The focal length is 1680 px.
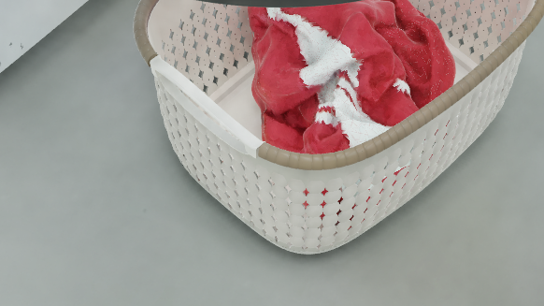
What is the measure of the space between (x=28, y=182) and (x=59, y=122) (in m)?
0.065

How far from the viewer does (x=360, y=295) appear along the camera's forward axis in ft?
4.207

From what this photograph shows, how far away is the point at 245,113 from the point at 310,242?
0.158 m

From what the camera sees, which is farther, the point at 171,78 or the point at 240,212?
the point at 240,212

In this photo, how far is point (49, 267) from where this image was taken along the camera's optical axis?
1.298 meters

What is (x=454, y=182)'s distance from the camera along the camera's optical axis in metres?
1.348

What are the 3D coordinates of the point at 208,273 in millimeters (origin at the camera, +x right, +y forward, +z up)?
(-49, 1294, -93)

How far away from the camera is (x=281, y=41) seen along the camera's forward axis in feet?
4.306

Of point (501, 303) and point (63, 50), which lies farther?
point (63, 50)

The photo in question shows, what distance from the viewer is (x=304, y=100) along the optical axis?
130.5 cm

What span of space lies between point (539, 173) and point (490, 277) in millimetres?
111

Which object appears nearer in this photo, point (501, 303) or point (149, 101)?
point (501, 303)

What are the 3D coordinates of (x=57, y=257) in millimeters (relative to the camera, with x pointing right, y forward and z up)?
(-166, 1304, -81)

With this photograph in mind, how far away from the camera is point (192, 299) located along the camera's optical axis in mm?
1280

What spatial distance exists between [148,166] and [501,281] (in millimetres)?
298

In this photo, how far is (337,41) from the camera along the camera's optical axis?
1.274 metres

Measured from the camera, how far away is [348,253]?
1.306 meters
